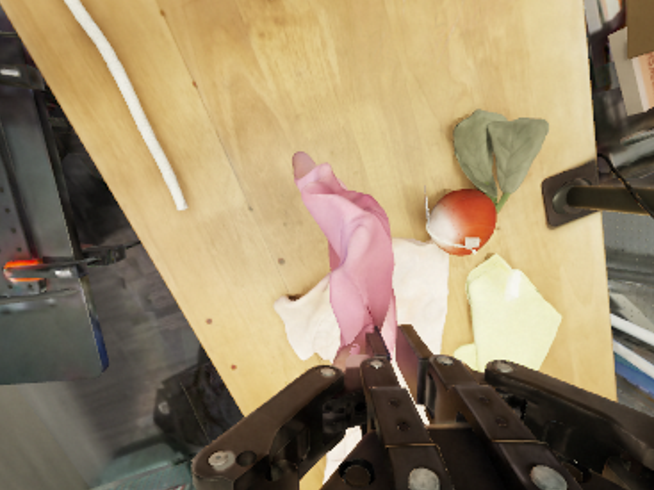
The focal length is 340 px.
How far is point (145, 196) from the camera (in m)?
0.405
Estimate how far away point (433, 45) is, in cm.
38.6
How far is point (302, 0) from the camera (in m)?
0.359
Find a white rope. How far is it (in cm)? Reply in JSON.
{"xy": [171, 182], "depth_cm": 38.9}
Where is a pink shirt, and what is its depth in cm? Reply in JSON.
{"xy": [350, 298], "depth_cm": 16.3}
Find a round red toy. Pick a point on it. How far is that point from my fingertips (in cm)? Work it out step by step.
Where the fingertips would meet: at (386, 343), depth ~ 17.0 cm
Round red toy: at (451, 223), depth ~ 38.8 cm
Ahead = object depth - fingertip depth = 38.8 - 17.0 = 21.8 cm
Right of the fingertips ~ 11.9 cm
Down from the fingertips ~ -10.6 cm
Total distance = sqrt(ahead**2 + right**2 + down**2) = sqrt(21.8**2 + 11.9**2 + (-10.6)**2) = 27.0 cm
